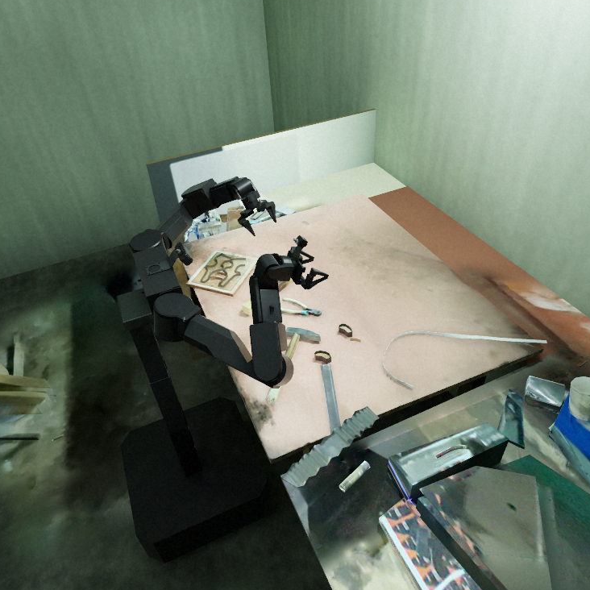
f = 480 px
Between point (417,106) and the grey metal strip seen at (331,408), the lens is nearest to the grey metal strip seen at (331,408).
Between point (479,210) and point (535,73), the lens is nearest to point (535,73).
Between the wooden panel seen at (209,271) and point (194,310), the lens is nearest to point (194,310).
Between point (567,212) and point (265,322), the lens is nearest to point (265,322).
A string stretched from point (417,106) to the wooden panel seen at (209,271) would measure 1.24 metres.
The range from the camera to point (538,258) is 1.88 metres.
